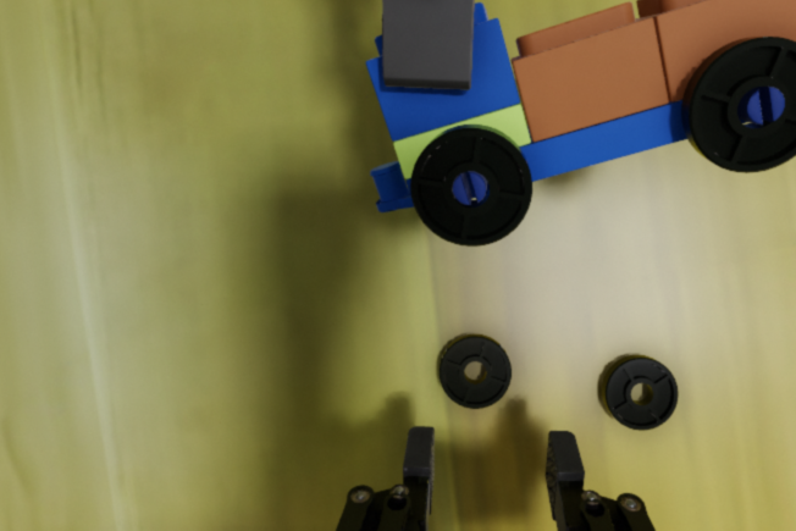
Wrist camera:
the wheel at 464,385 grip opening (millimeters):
26
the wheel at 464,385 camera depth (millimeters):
206
